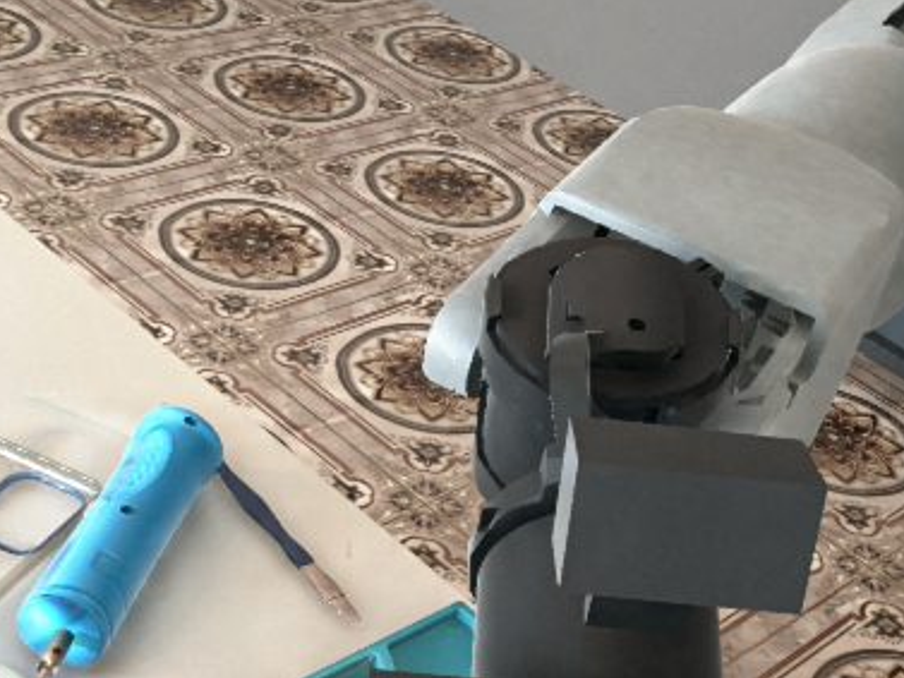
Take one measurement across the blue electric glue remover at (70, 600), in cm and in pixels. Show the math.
Real size ≈ 3.5 cm
Edge pixels: (38, 580), (117, 630)
Apparent size = √((117 - 38)² + (630 - 580)²) = 93 px
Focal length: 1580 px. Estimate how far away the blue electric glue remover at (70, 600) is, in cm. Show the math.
Distance = focal length × real size / apparent size = 1580 × 3.5 / 93 = 59.5 cm
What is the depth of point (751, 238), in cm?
44.7
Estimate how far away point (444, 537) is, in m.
1.913
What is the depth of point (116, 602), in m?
0.597
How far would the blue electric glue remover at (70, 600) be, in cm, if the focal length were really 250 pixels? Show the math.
Distance = focal length × real size / apparent size = 250 × 3.5 / 93 = 9.4 cm
